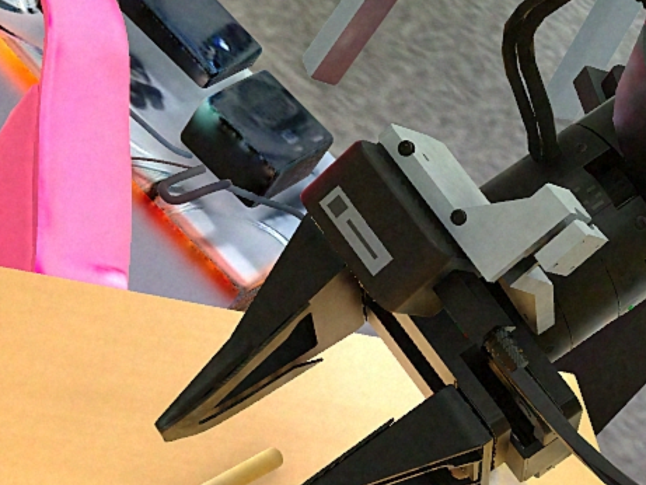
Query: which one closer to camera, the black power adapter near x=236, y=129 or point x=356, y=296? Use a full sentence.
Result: Depth-wise, of the black power adapter near x=236, y=129 and point x=356, y=296, the nearer is point x=356, y=296.
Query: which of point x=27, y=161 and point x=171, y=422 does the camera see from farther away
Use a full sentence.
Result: Between point x=27, y=161 and point x=171, y=422, the more distant from the lens is point x=27, y=161.
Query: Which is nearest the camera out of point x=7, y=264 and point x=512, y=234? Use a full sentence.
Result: Of point x=512, y=234 and point x=7, y=264, the one nearer the lens is point x=512, y=234.
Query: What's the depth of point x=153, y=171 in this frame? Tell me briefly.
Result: The picture puts point x=153, y=171 at a depth of 51.5 inches.
